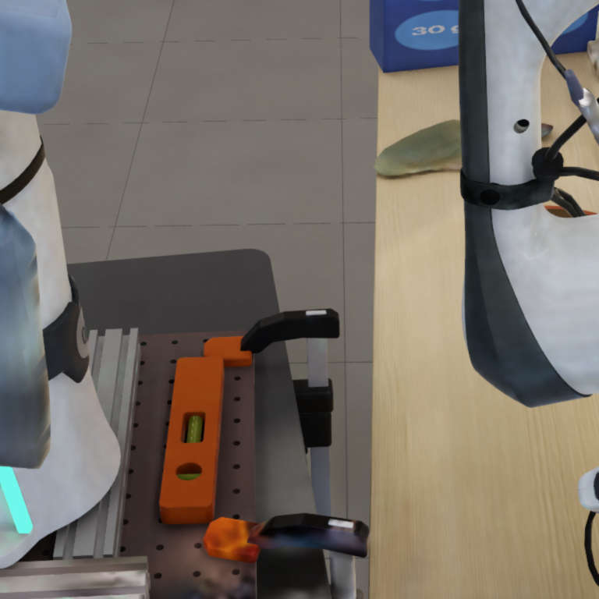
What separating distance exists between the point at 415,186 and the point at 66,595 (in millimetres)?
830

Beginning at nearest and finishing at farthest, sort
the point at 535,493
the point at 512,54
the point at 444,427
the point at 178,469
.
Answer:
1. the point at 512,54
2. the point at 178,469
3. the point at 535,493
4. the point at 444,427

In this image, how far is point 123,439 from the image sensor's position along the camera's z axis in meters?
0.927

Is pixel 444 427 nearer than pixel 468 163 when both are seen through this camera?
No

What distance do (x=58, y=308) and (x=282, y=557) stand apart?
0.232 meters

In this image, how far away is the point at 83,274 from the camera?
117.0 centimetres

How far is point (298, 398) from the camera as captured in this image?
1.056m

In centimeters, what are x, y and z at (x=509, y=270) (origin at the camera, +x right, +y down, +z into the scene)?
(10.9, -1.5, 67.7)

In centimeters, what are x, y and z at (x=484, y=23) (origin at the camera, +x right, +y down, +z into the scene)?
(9.0, -13.4, 63.6)

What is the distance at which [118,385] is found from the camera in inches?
38.87

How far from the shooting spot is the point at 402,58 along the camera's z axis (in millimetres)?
1773

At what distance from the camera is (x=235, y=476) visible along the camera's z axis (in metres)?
0.928

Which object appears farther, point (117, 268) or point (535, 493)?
point (117, 268)

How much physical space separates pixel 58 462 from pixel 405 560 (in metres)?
0.336

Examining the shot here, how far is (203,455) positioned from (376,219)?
606 millimetres

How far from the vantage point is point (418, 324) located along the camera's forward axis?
1.305 meters

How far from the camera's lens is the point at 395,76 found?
177.3 centimetres
